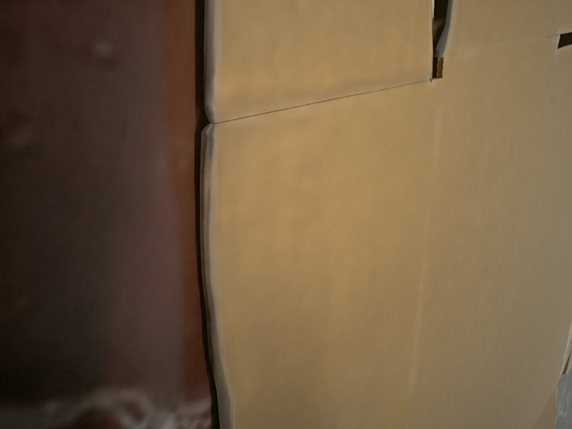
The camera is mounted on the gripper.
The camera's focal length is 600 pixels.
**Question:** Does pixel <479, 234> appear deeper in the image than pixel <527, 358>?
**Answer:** No.

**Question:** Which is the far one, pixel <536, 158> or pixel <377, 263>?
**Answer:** Pixel <536, 158>.

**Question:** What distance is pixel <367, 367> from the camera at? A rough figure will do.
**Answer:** ~10 centimeters.

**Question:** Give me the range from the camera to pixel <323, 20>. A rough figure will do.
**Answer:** ~7 centimeters.

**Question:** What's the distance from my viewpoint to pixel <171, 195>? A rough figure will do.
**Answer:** ~7 centimeters.

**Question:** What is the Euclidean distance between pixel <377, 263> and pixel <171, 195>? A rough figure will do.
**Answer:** ~4 centimeters.

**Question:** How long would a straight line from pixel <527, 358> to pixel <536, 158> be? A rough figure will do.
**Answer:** ~8 centimeters.

